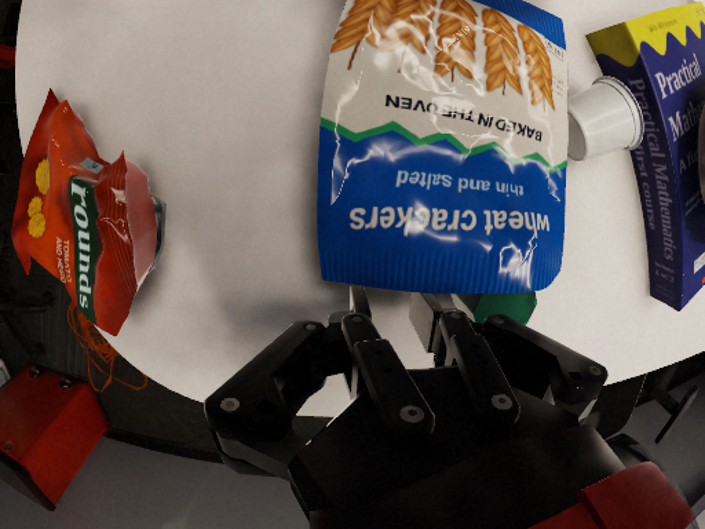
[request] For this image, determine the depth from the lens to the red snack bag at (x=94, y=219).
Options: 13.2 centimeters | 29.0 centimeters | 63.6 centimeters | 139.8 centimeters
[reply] 13.2 centimeters
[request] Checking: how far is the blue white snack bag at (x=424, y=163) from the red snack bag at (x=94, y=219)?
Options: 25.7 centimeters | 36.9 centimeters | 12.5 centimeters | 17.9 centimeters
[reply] 17.9 centimeters
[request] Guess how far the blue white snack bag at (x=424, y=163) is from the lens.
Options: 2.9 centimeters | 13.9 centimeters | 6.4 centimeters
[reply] 13.9 centimeters
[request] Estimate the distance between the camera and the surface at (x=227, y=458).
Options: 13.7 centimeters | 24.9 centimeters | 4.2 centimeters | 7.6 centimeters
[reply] 7.6 centimeters
